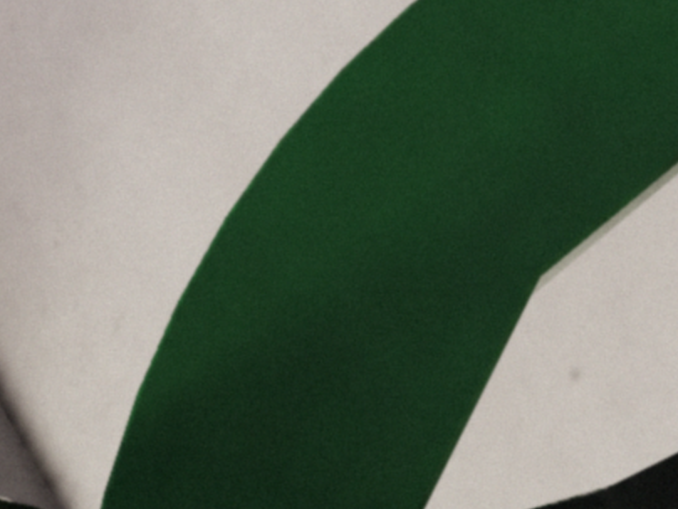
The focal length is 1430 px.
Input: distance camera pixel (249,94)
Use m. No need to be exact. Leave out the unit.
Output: 0.27
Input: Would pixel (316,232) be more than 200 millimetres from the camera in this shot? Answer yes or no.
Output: No
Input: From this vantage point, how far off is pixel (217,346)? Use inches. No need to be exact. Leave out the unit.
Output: 3
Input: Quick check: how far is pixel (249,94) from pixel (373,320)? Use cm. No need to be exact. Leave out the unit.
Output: 18
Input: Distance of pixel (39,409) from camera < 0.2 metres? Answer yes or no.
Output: No
